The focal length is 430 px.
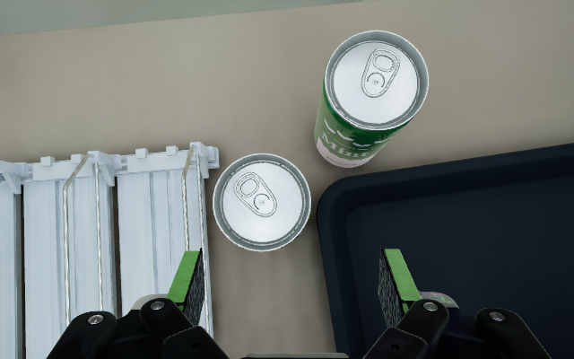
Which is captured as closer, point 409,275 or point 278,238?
point 409,275

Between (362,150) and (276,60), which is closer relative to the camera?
(362,150)

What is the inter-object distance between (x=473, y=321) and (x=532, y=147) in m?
0.252

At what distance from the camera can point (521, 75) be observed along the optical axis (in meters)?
0.353

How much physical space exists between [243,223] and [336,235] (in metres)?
0.114

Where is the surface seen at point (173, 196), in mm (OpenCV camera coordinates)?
(-88, 13, 337)

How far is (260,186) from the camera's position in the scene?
23.2cm

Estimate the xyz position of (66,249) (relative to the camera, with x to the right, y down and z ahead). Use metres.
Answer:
(-0.134, 0.042, 0.264)

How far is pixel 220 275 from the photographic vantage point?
1.119 ft

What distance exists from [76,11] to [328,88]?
4.498 feet

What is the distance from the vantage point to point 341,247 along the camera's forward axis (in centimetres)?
32.8

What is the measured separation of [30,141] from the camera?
14.07 inches

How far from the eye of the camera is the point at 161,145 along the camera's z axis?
1.162ft

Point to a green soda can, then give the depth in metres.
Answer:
(357, 96), 0.220 metres

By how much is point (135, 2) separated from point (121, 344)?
138.7cm

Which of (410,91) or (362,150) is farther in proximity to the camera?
(362,150)

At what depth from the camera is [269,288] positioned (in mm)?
339

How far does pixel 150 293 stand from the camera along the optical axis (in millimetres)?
329
